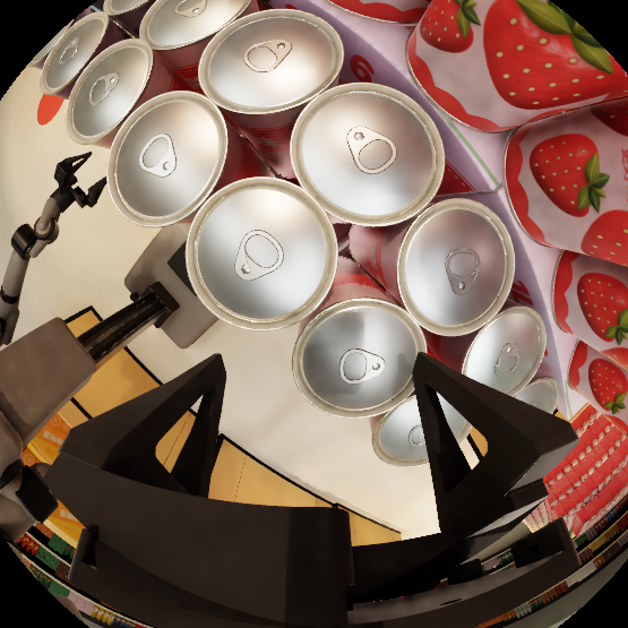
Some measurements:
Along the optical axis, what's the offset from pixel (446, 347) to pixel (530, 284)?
-40 millimeters

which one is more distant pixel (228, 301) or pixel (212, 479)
pixel (212, 479)

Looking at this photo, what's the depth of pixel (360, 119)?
108 millimeters

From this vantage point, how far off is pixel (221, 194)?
121 millimeters

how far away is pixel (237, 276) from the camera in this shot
133 millimeters

